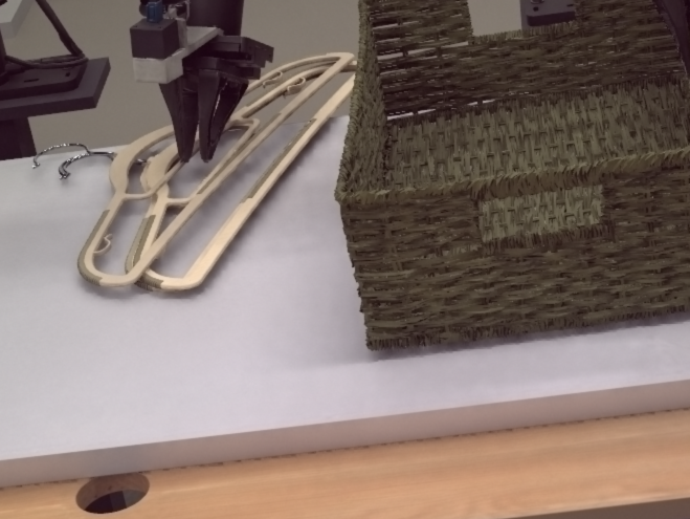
Please verify whether the lens is less than 300 cm from the green woven basket near (373,226). Return a boolean.
True
Find the distance between the beige clothes hanger near (117,170) and the camera. Measure in cm.
Roughly 180 cm.
How far away from the viewer does the point at (143,513) sit (cm)?
Roughly 139 cm.
The point at (449,281) and the point at (535,55): which of them is farther from the lens?
The point at (535,55).
